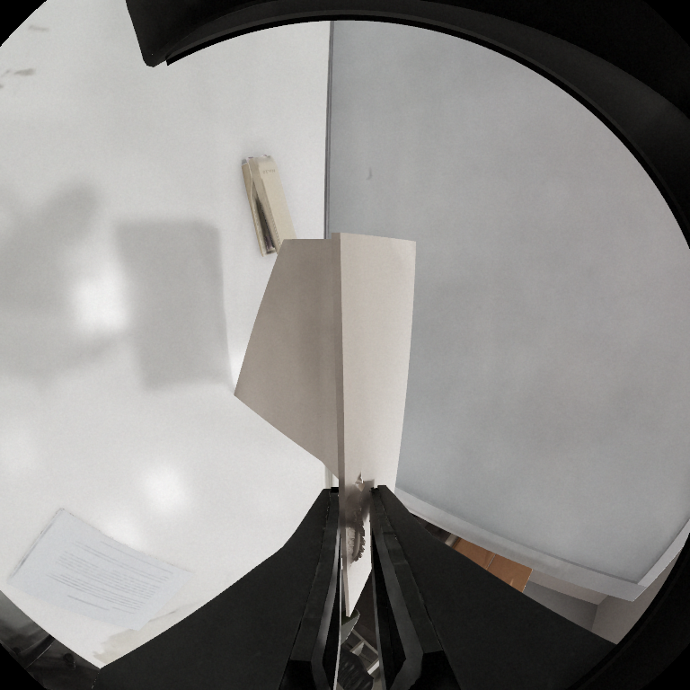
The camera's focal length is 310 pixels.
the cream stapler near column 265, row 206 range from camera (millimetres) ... 266
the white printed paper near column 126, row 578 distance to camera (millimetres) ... 235
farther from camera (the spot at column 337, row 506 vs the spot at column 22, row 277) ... spot at column 22, row 277
